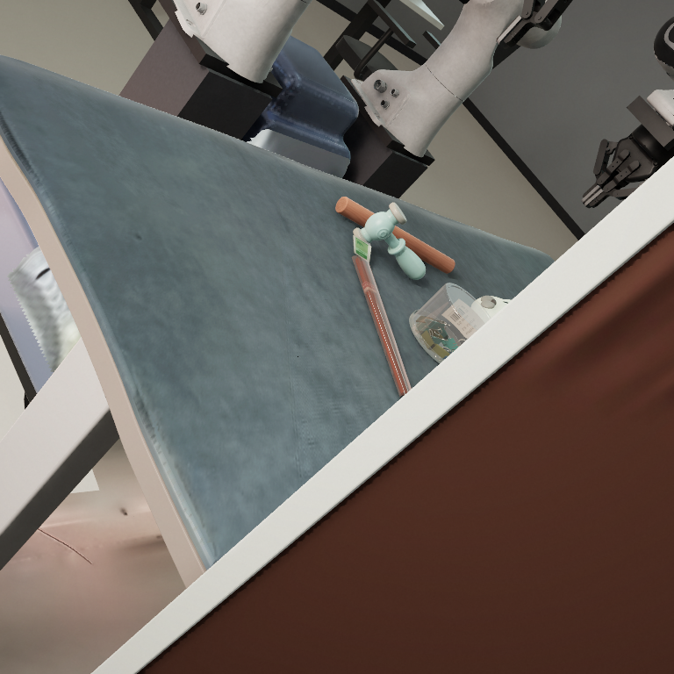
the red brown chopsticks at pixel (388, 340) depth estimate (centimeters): 89.8
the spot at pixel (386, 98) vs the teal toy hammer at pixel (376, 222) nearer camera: teal toy hammer at pixel (376, 222)
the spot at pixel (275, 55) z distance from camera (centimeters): 118.9
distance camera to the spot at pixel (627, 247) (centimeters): 34.2
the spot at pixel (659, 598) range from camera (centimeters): 34.5
